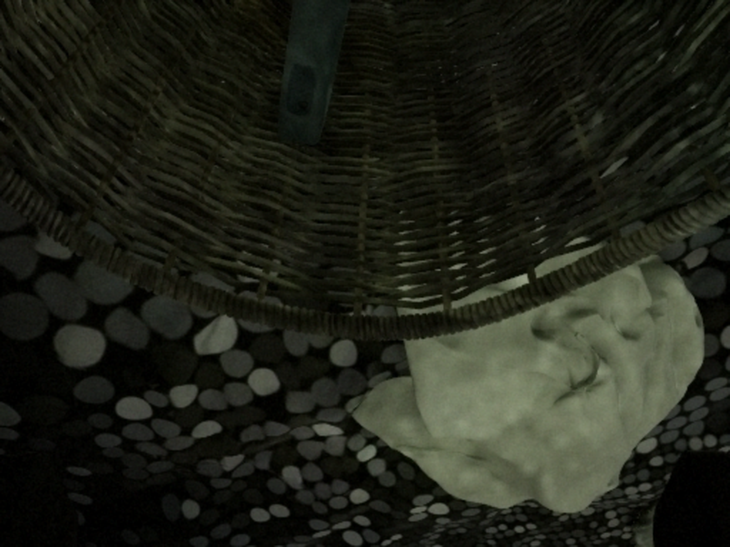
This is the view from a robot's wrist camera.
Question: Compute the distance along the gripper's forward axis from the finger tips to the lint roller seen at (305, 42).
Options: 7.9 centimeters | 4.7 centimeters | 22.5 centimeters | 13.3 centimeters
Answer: 22.5 centimeters

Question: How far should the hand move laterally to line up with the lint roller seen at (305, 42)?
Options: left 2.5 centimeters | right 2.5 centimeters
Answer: left 2.5 centimeters

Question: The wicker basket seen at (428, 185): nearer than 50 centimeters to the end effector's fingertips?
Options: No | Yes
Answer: Yes

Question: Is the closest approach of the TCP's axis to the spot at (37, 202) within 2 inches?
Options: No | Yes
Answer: No

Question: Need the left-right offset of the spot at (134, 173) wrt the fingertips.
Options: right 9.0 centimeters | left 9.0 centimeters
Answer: left 9.0 centimeters

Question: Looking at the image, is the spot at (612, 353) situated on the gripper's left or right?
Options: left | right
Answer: right

